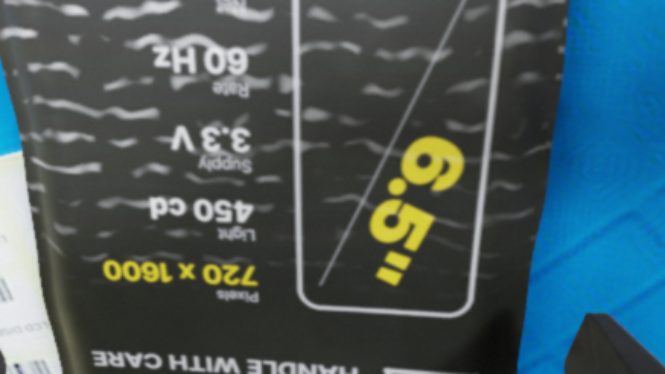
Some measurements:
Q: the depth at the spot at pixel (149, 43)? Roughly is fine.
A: 11 cm
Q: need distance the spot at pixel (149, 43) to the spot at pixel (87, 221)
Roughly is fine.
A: 3 cm
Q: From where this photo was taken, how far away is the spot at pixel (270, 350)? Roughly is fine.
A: 13 cm
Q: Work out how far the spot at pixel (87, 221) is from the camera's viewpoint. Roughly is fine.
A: 12 cm
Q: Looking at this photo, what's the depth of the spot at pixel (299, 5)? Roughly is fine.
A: 11 cm
